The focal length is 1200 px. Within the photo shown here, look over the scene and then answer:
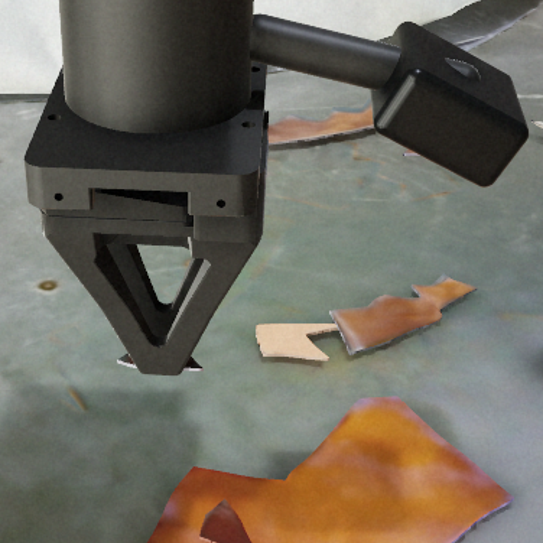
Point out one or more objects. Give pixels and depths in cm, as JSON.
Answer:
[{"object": "small brown leather scrap", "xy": [394, 312], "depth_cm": 51.7}, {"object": "small tan notched leather scrap", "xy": [299, 342], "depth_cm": 49.6}]

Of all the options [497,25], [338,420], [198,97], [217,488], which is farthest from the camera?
[497,25]

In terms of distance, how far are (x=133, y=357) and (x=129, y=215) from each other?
6.9 cm

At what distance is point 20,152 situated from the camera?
0.644 meters

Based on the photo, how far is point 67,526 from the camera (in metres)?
0.409

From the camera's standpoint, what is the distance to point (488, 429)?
1.507ft

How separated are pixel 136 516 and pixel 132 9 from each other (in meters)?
0.180

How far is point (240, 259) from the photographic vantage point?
0.368 m

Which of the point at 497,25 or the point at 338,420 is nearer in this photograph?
the point at 338,420

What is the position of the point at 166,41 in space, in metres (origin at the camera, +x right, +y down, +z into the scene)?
(-0.029, -0.063, 0.330)

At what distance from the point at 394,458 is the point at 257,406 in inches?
2.36

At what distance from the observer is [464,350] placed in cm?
50.2

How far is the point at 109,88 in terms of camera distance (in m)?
0.339

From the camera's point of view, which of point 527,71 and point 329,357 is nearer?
point 329,357

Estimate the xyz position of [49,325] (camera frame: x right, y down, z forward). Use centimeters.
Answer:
(-9.5, 2.3, 51.0)

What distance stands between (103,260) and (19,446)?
103 millimetres

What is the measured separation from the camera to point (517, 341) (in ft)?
1.668

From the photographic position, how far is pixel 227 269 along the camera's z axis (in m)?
0.372
